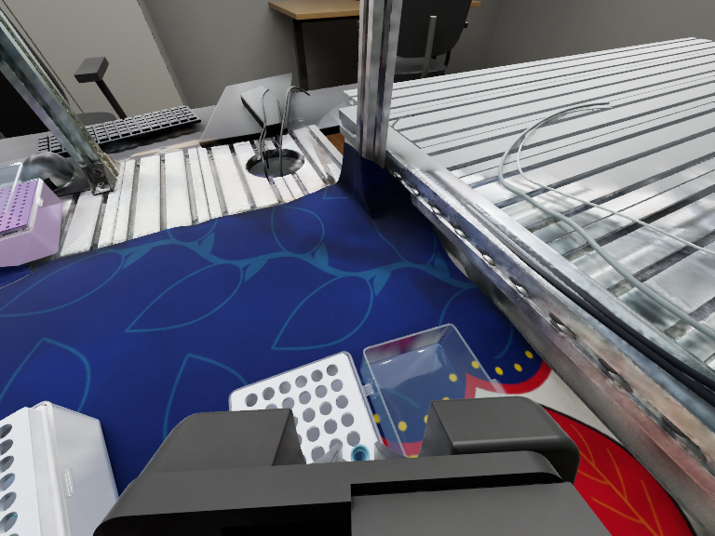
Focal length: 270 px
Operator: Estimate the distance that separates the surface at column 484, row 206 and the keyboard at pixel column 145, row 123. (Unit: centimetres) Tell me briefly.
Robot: Somewhere around 68 centimeters.
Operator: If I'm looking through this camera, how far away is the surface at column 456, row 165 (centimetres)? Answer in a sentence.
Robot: The camera is 33 centimeters from the surface at column 456, row 165.
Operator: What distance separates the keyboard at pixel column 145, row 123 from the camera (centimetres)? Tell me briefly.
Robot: Roughly 56 centimeters from the viewpoint.
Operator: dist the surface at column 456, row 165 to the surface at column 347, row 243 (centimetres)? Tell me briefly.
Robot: Estimated: 17 centimeters.
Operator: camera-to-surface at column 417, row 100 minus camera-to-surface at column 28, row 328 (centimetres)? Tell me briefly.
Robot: Close to 21 centimeters.
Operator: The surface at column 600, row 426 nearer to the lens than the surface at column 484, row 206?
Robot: Yes.
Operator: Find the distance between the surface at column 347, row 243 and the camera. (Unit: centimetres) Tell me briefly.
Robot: Estimated at 34 centimeters.
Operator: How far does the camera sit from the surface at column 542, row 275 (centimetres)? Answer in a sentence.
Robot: The camera is 21 centimeters from the surface at column 542, row 275.
